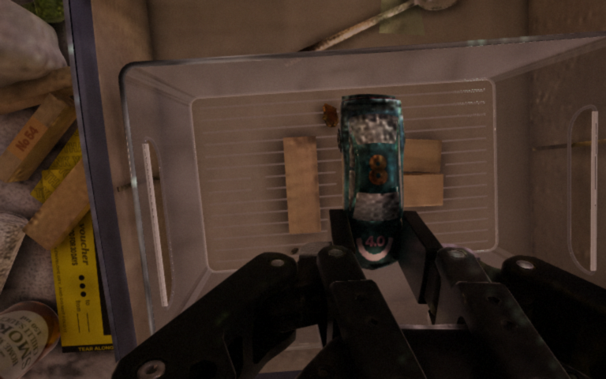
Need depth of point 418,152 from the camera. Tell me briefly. In camera coordinates, point 418,152 has a depth of 304 millimeters.
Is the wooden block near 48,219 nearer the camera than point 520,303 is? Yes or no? No
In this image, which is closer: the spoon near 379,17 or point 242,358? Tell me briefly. Looking at the spoon near 379,17 and point 242,358, what sits nearer the lens is point 242,358.
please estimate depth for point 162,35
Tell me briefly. The depth of point 162,35 is 303 millimeters.
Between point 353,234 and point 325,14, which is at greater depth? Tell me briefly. Looking at point 353,234 and point 325,14, the one further back is point 325,14.
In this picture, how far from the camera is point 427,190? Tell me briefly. The distance from the camera to point 427,190 is 308 millimeters.
